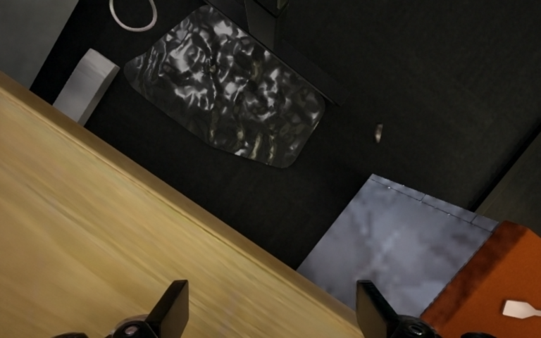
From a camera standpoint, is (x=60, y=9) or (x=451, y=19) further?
(x=451, y=19)

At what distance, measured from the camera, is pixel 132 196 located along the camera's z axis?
0.193 meters

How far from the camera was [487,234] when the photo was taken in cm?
40.9

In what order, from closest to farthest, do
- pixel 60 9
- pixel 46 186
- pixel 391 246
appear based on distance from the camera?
pixel 46 186 → pixel 391 246 → pixel 60 9

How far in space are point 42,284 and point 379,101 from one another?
2.965 feet

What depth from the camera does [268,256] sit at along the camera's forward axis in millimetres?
221

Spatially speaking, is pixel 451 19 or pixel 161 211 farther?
pixel 451 19

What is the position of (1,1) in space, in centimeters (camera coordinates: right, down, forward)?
(-59.9, -37.4, 62.3)

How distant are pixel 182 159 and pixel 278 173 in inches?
12.35

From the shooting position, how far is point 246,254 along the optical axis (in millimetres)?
200

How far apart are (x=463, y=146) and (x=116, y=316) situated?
3.406ft

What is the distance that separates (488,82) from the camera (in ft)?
2.902

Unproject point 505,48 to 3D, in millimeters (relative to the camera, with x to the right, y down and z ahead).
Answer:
(731, -376, 872)

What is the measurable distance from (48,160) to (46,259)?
7.0 cm

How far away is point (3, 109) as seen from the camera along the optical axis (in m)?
0.184

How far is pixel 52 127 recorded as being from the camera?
186 millimetres

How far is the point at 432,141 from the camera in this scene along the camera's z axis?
90.6cm
